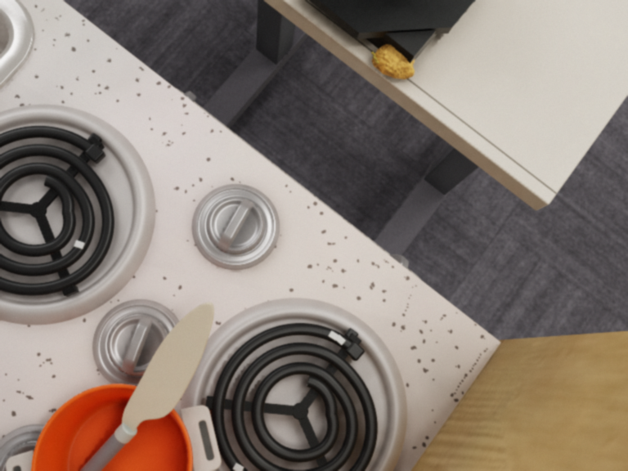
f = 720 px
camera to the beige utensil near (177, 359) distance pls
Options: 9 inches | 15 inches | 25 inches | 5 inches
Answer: 15 inches
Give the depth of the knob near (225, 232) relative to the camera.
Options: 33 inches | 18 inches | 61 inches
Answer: 18 inches
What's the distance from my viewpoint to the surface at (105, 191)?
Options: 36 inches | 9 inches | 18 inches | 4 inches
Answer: 18 inches
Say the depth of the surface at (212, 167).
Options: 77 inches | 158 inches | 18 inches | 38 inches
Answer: 18 inches
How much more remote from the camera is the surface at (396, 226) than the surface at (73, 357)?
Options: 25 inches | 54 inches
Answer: 25 inches
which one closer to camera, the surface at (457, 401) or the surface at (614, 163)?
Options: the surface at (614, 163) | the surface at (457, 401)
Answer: the surface at (457, 401)
